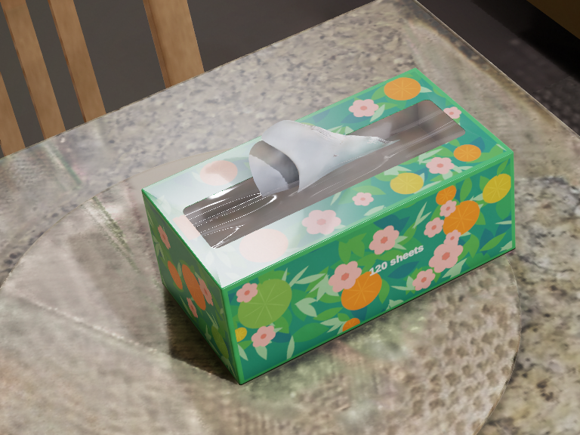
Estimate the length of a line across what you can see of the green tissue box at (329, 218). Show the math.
Actual span: about 24.9 cm
Edge pixels: (172, 296), (497, 137)
Span in the image = sqrt((497 - 172)^2 + (296 - 137)^2) = 362 px
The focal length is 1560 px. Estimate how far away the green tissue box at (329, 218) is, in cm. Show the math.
Depth = focal length * actual span / span in the image = 1560 * 24.9 / 362 = 107.3 cm
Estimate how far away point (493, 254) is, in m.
1.101
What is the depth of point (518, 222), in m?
1.140
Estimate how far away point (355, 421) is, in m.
1.009
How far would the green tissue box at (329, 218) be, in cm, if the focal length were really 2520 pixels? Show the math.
Depth = focal length * actual span / span in the image = 2520 * 24.9 / 362 = 173.3 cm
